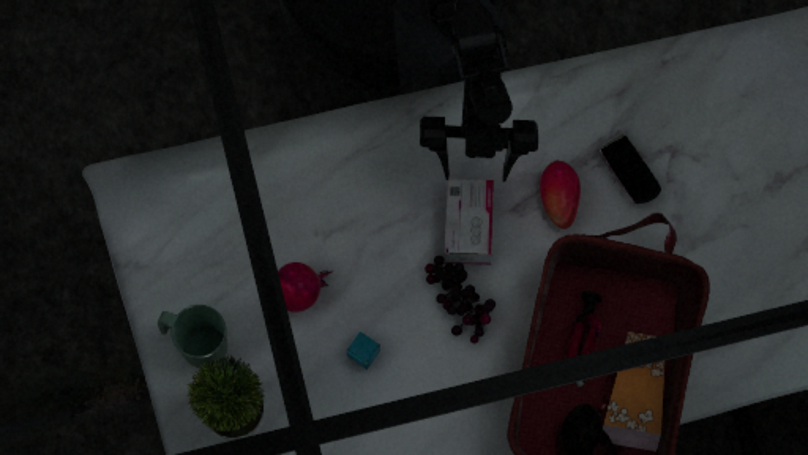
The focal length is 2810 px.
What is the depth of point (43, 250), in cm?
543.9
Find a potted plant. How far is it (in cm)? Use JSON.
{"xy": [239, 409], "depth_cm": 437.8}
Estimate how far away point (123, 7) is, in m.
5.584
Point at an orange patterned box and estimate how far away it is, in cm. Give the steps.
Pixel: (630, 392)
Edge pixels: (609, 402), (662, 406)
Size in pixels = sqrt((662 - 609)^2 + (406 - 402)^2) = 53 px
Real size: about 8.5 cm
Distance from the camera = focal length * real size / size in pixels = 2810 * 8.5 / 53 = 450.7 cm
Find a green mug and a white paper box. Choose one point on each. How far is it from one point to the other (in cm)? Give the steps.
Green mug: at (196, 330), depth: about 463.1 cm
White paper box: at (466, 212), depth: about 461.7 cm
Difference across the image: about 48.6 cm
Depth difference = 463.1 - 461.7 = 1.4 cm
Distance = sqrt(difference across the image^2 + depth difference^2) = sqrt(48.6^2 + 1.4^2) = 48.6 cm
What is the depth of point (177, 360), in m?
4.621
